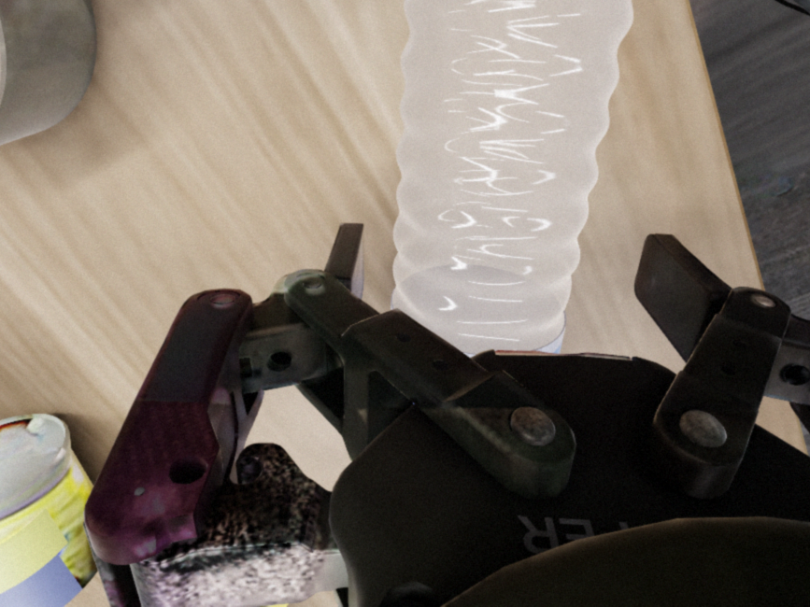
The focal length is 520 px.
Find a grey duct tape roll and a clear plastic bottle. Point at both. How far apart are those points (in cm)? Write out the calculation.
Grey duct tape roll: at (51, 31), depth ≈ 15.4 cm
Clear plastic bottle: at (501, 261), depth ≈ 14.7 cm
Difference in the image plane ≈ 14.8 cm
Depth difference = 15.4 − 14.7 = 0.7 cm
Total distance = √(difference in the image plane² + depth difference²) = √(14.8² + 0.7²) = 14.8 cm
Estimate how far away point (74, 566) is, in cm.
22.8
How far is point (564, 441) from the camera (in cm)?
7.3
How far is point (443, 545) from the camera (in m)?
0.065
